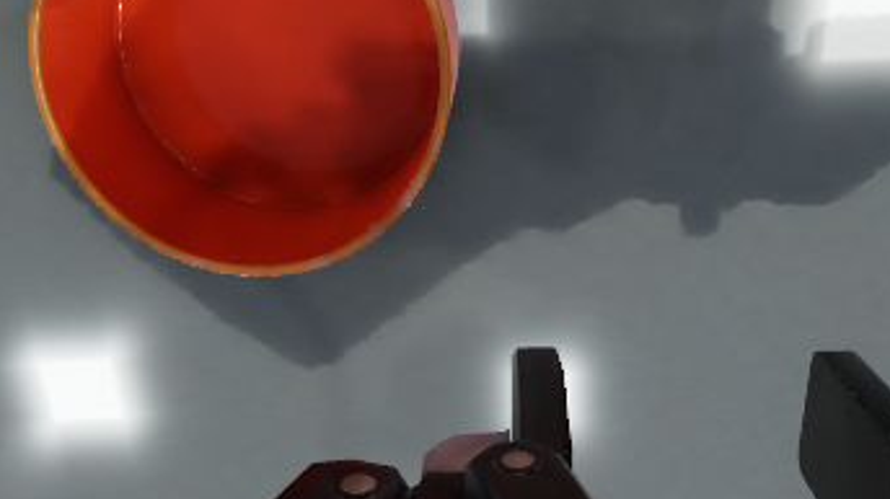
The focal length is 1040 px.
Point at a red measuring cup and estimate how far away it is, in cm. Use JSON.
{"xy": [184, 58], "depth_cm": 20.8}
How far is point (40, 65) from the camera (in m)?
0.178
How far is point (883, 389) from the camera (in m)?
0.149
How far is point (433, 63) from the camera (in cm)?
20.4
